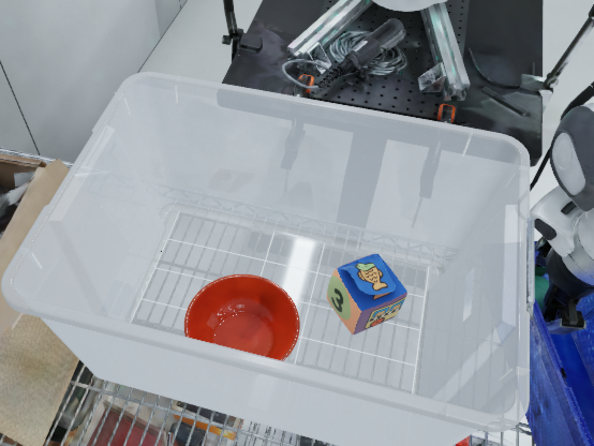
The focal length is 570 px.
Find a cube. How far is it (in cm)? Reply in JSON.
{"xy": [362, 305], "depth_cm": 78.6}
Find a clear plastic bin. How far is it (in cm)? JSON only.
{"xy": [342, 172], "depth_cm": 83.7}
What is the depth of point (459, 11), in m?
1.231
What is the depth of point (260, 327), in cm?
85.1
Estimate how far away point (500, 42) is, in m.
1.190
